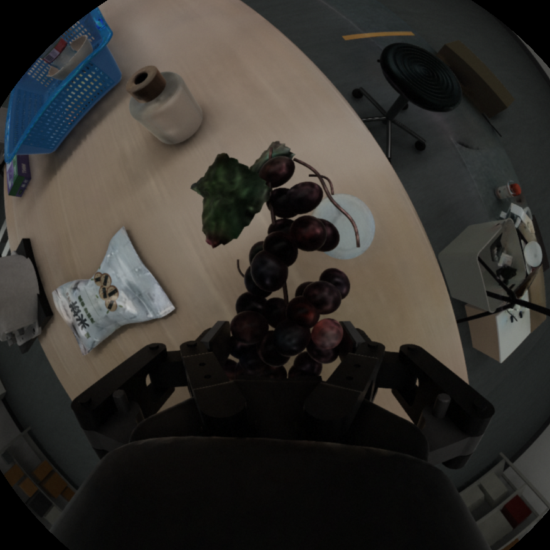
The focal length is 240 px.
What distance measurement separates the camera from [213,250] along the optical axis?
0.27m

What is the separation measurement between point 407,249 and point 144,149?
37.9 cm

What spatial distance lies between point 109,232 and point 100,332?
0.463ft

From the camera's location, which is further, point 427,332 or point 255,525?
point 427,332

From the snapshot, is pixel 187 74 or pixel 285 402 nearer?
pixel 285 402

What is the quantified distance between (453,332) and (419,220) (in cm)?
17.2

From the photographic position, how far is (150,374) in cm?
9.4

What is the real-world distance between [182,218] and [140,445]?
28.4 centimetres

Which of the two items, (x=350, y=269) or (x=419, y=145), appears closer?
(x=350, y=269)

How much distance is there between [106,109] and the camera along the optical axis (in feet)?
0.86

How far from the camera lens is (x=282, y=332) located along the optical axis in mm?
120

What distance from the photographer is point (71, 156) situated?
0.888 feet

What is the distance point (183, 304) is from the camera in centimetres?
28.0

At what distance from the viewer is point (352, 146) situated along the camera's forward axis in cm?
25.3

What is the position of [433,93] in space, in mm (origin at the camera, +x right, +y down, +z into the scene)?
(490, -598, 473)

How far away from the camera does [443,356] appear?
0.883ft

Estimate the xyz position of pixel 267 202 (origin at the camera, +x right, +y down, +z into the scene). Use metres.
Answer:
(-0.005, -0.043, 0.135)
